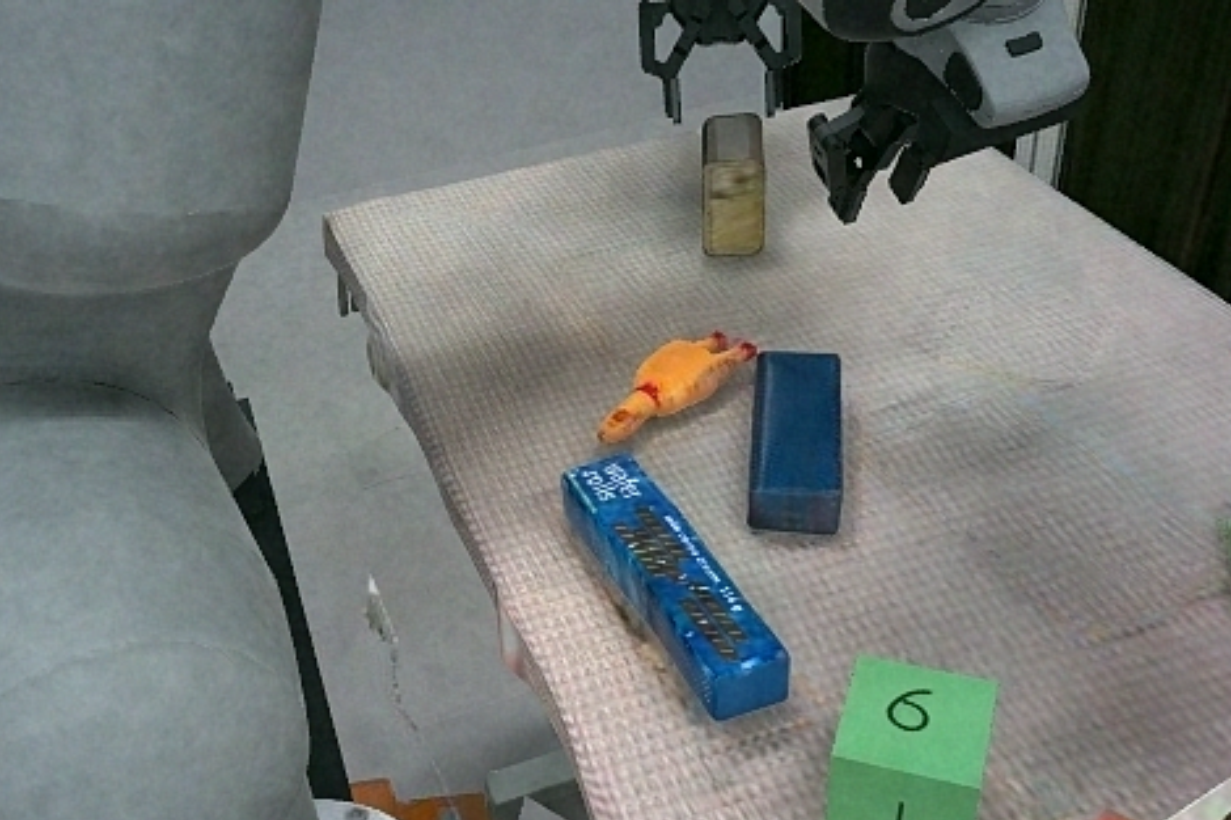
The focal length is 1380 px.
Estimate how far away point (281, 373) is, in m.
2.405
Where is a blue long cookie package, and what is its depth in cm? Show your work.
Position in the image: (632, 533)
Opposite edges: (638, 612), (715, 557)
Size in pixels = √((715 - 638)² + (612 - 557)²) = 95 px
Physical size ≈ 5.7 cm
Distance from the camera = focal length × physical size / size in pixels = 1380 × 5.7 / 95 = 82.8 cm
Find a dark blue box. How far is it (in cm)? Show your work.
Position in the image: (800, 417)
Opposite edges: (752, 442), (842, 442)
Size in pixels = 842 - 752 = 90 px
Physical size ≈ 5.8 cm
Distance from the camera = focal length × physical size / size in pixels = 1380 × 5.8 / 90 = 88.9 cm
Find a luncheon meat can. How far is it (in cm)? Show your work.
Position in the image: (729, 189)
Opposite edges: (734, 113), (734, 259)
Size in pixels = 259 - 113 = 146 px
Physical size ≈ 12.6 cm
Distance from the camera = focal length × physical size / size in pixels = 1380 × 12.6 / 146 = 119.1 cm
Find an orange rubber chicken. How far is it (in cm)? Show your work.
Position in the image: (666, 368)
Opposite edges: (656, 351), (684, 408)
Size in pixels = √((684 - 656)² + (408 - 351)²) = 64 px
Physical size ≈ 4.7 cm
Distance from the camera = focal length × physical size / size in pixels = 1380 × 4.7 / 64 = 101.3 cm
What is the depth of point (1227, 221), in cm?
141.9
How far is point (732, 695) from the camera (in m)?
0.751
